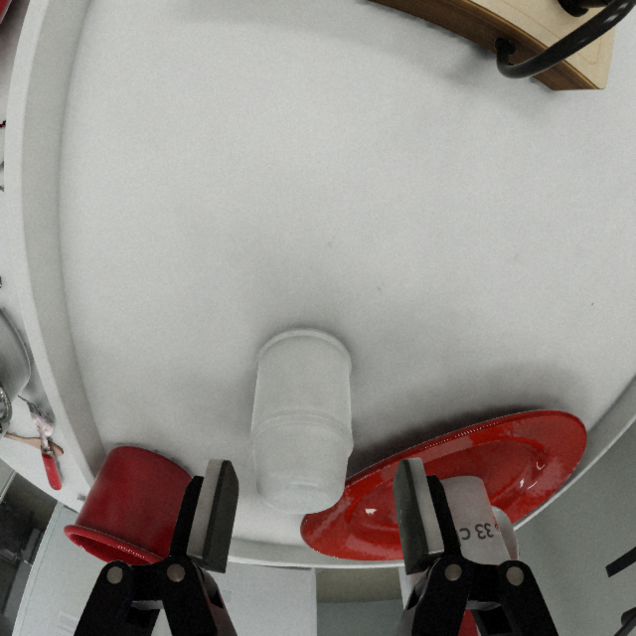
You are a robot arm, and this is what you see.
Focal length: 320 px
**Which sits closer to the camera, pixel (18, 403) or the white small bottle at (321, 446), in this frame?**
The white small bottle at (321, 446), by the look of it.

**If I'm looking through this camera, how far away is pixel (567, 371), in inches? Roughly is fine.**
7 in, roughly.

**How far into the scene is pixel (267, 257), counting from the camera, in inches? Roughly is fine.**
5 in, roughly.

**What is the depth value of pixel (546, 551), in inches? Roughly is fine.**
It's 43 in away.

